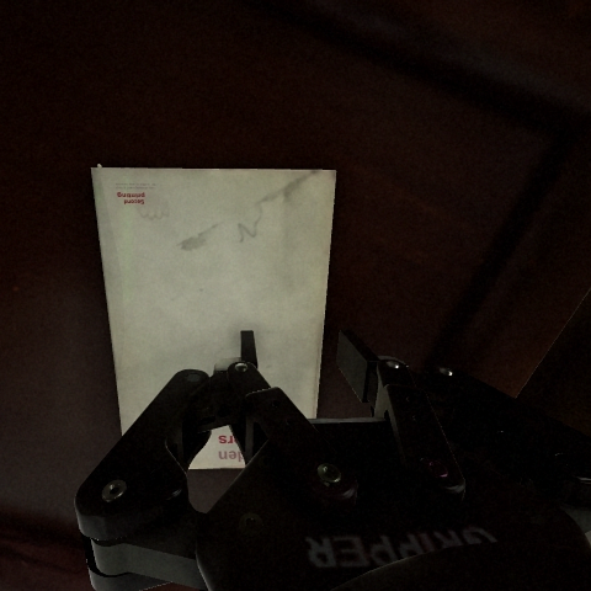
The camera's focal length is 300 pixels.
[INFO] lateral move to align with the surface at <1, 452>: left 19.6cm
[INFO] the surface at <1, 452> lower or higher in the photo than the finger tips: lower
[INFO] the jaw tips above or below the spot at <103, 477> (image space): above
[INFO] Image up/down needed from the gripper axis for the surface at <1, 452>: down
